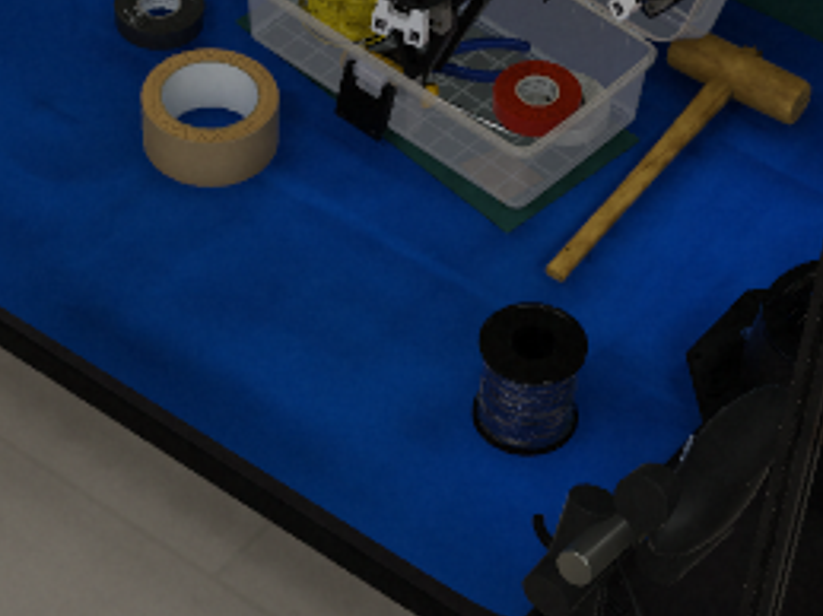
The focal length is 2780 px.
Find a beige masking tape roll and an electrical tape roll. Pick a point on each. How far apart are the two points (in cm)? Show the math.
Beige masking tape roll: at (170, 138), depth ≈ 221.7 cm
Electrical tape roll: at (179, 30), depth ≈ 233.5 cm
Offset in the image plane ≈ 10.6 cm
Depth offset = 233.5 − 221.7 = 11.8 cm
Straight-line distance = √(offset in the image plane² + depth offset²) = √(10.6² + 11.8²) = 15.9 cm
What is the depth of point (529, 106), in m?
2.264
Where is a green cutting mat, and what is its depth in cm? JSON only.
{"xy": [497, 214], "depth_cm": 224.0}
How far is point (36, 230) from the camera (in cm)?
221.1
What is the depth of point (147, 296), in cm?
217.1
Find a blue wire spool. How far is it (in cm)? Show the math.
Location: (548, 382)
Edge pixels: (520, 456), (538, 302)
Apparent size = √((538 − 520)² + (456 − 302)²) = 155 px
True size ≈ 11.7 cm
Distance from the camera = focal length × true size ÷ apparent size = 2780 × 11.7 ÷ 155 = 209.8 cm
